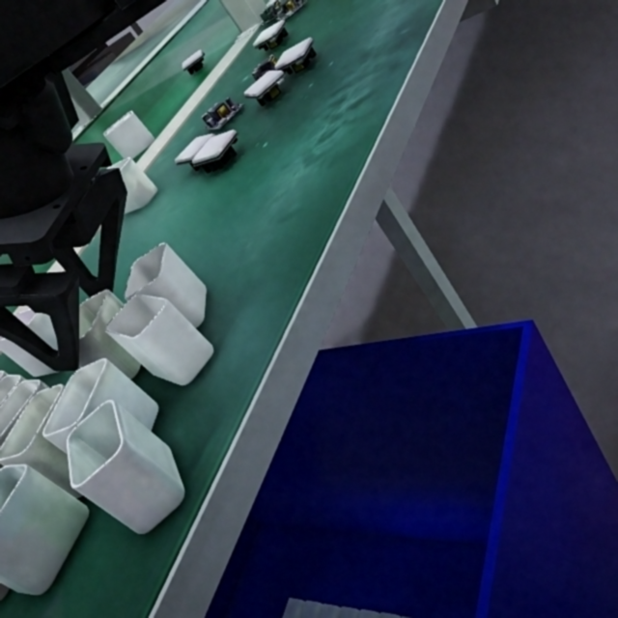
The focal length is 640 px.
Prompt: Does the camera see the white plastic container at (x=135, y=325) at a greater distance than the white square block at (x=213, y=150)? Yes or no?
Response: no

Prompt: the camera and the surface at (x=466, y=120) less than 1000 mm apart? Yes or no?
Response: no

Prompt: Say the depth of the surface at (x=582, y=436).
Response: 521 mm

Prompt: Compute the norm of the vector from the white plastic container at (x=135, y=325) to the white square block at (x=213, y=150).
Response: 244 mm

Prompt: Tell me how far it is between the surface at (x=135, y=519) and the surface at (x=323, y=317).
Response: 147 mm

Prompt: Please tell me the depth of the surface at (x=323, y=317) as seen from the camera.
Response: 362 mm

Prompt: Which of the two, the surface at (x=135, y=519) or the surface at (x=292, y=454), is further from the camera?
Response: the surface at (x=292, y=454)

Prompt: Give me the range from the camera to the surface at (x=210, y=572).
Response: 275 mm

